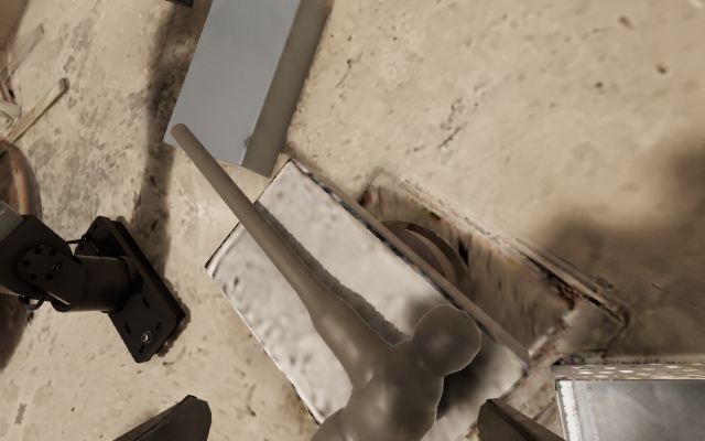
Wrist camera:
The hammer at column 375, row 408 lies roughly 3 inches from the fingertips.
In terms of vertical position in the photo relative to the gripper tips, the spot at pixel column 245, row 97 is further up.
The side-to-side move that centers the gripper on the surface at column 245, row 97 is 4 inches to the left.
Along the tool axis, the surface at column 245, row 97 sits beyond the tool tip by 13 inches.
